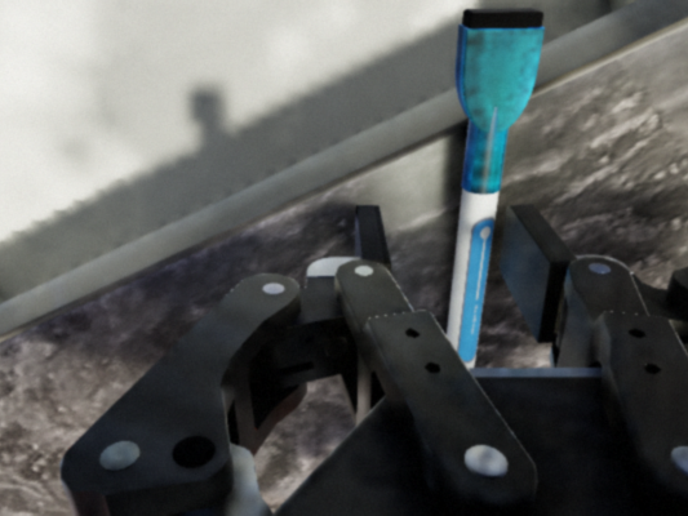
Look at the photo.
Depth estimate for the surface at (39, 367), please. Report lengths in m. Round it. Format: JSON

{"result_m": 0.20}

What's the distance to the blue marker at (491, 145) from the camera position? Report lengths in m. Round it. Format: JSON

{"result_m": 0.15}

Distance of the surface at (180, 347) from the lens? Report lengths in m. Round it. Format: JSON

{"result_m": 0.10}

